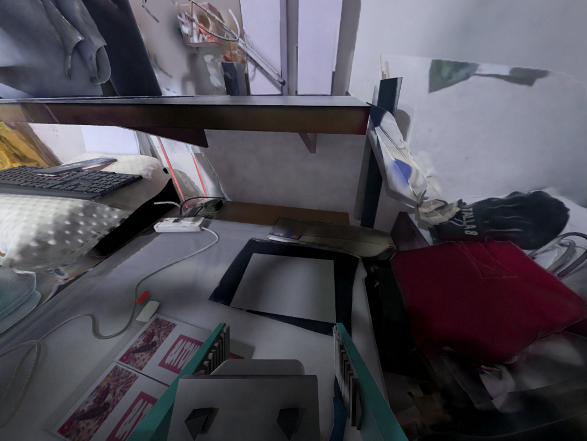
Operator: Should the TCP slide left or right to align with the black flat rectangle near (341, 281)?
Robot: right
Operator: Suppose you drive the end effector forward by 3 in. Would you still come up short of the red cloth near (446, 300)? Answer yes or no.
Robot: Yes
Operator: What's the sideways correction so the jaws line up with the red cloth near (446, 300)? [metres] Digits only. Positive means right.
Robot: 0.271
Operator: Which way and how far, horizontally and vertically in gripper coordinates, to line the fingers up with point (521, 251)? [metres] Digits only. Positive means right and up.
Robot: 0.406, 0.028
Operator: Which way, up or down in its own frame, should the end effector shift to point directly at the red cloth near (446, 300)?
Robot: down
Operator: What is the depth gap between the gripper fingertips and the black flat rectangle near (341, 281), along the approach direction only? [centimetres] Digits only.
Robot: 27.6
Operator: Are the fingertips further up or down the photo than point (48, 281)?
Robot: Down
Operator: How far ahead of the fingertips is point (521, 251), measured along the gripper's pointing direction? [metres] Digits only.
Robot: 0.181
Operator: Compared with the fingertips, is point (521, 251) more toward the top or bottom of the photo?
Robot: Top
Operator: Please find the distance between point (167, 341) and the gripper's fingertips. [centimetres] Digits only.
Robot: 30.2
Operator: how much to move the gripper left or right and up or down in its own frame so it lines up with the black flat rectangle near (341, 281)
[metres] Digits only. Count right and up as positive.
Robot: 0.118, -0.060
